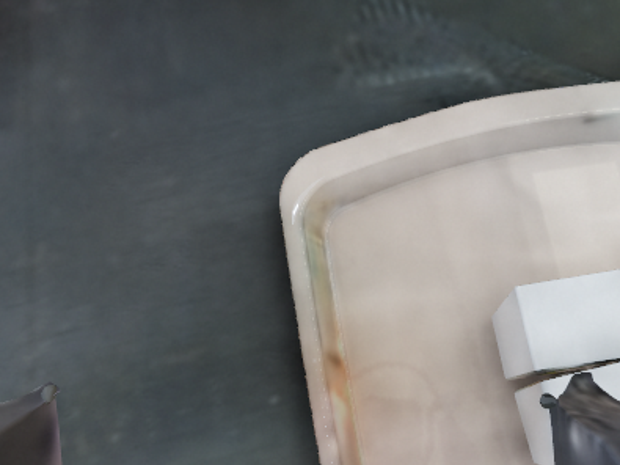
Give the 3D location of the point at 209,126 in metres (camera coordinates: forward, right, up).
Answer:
(0.209, -0.035, 0.039)

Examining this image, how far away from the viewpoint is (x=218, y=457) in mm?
171

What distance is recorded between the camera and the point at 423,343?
0.17m

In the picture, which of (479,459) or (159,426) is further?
(159,426)

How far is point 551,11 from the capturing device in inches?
8.07

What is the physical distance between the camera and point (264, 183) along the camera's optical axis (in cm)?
19.9

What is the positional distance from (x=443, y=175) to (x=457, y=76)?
4.3 cm

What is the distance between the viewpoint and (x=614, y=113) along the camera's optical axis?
0.572ft

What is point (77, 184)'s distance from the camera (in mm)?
209

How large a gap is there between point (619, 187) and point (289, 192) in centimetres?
11.1

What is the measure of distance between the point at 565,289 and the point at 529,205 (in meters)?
0.05

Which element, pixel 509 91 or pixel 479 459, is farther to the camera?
pixel 509 91

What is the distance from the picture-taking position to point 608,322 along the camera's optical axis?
12.9 centimetres

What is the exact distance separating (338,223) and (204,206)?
0.154ft

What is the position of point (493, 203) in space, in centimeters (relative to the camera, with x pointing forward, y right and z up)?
(18.0, 6.2, 1.0)

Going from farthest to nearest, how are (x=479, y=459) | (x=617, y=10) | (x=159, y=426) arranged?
(x=617, y=10) > (x=159, y=426) > (x=479, y=459)

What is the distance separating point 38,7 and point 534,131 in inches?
7.88

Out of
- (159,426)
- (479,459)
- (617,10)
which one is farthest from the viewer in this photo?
(617,10)

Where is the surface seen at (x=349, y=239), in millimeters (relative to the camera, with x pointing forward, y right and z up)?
(184, 14, -2)

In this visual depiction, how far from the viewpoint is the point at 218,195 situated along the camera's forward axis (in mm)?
200

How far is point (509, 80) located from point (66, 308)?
0.17 metres

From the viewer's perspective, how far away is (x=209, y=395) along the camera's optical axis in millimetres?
178

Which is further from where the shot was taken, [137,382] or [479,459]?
[137,382]
